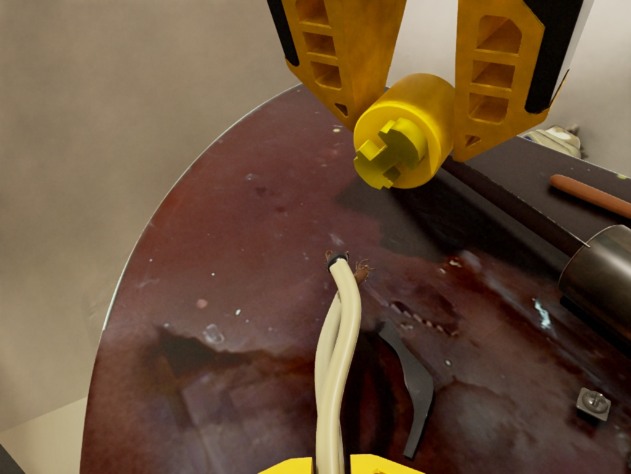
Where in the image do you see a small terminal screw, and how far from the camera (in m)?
(595,407), 0.125 m

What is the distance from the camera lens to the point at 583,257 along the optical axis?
0.146 metres

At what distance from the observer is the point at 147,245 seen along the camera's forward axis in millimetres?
185

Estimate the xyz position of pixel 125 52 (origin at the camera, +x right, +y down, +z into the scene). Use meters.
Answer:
(-0.212, -0.205, 0.516)

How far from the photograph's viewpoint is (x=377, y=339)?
0.150 metres

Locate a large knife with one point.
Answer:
(604,268)

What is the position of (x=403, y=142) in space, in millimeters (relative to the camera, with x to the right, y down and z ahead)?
(27, -29, 142)

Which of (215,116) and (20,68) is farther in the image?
(215,116)

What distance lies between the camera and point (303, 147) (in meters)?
0.248

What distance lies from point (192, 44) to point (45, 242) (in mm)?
311

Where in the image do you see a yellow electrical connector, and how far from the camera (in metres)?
[398,142], 0.143 metres

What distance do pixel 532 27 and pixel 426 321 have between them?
0.092 m

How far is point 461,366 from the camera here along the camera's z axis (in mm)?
142

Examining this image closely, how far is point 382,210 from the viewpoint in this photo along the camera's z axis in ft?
0.671

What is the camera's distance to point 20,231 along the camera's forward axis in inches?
22.40

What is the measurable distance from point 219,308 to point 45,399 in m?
0.738

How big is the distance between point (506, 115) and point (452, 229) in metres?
0.071

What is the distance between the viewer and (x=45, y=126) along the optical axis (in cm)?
51.7

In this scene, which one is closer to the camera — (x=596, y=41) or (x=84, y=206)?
(x=596, y=41)
